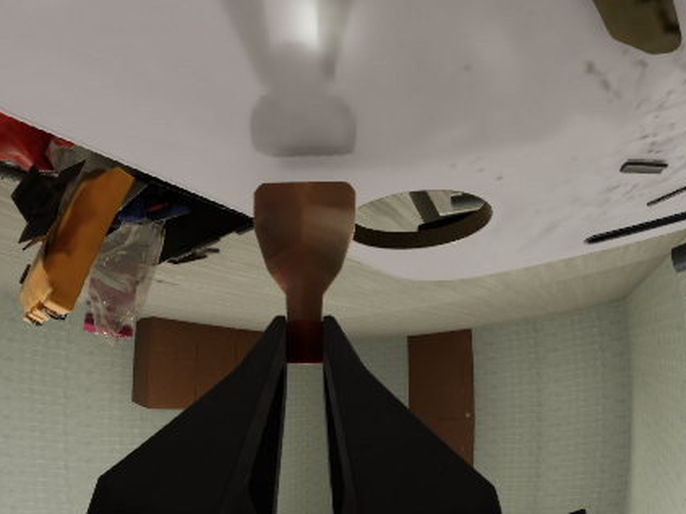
[request] Is the separation between the small orange bottle near x=305, y=218 and the tool tip below 20 mm?
[reply] No
